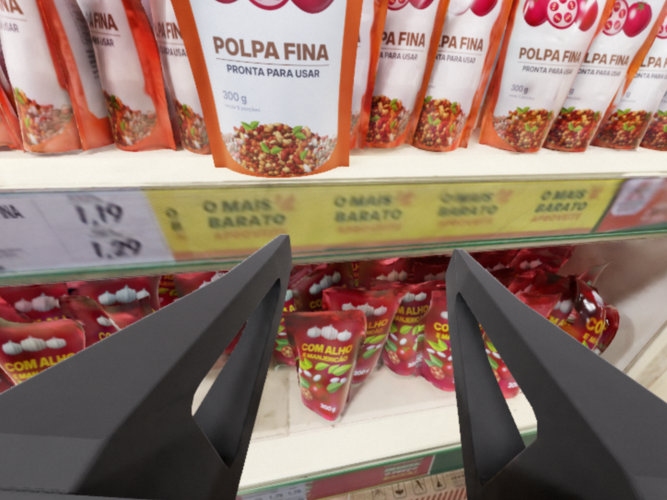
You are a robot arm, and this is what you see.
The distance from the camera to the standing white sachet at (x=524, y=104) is 28 cm.
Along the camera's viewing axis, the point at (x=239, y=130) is 22 cm out.
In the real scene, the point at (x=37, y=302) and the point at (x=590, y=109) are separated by 68 cm, point to point.
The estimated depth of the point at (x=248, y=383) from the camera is 9 cm.
